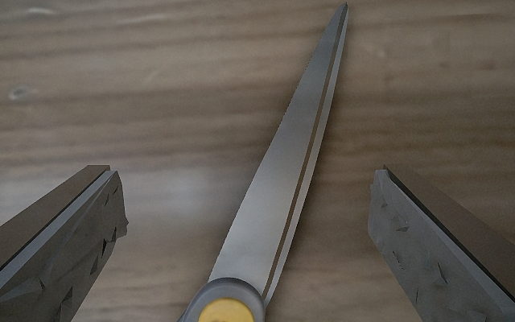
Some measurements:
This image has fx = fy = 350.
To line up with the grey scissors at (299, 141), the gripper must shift right.
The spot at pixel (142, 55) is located 0.057 m from the end effector's fingertips.
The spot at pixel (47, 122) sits 0.070 m from the gripper's fingertips.
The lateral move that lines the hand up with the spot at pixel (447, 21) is 0.057 m right.
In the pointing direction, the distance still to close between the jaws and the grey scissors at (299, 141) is 0.026 m.
